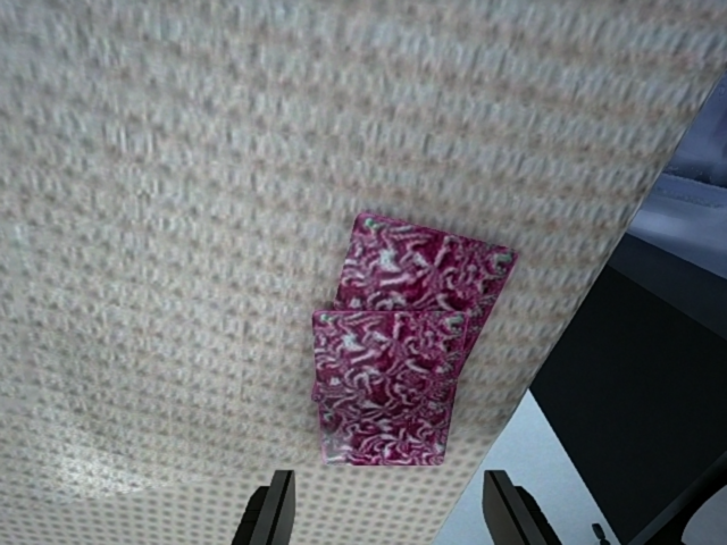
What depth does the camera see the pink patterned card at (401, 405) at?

140 millimeters.

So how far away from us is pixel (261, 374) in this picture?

140 millimeters.

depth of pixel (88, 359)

137 millimeters.

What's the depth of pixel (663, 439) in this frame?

195 millimeters.

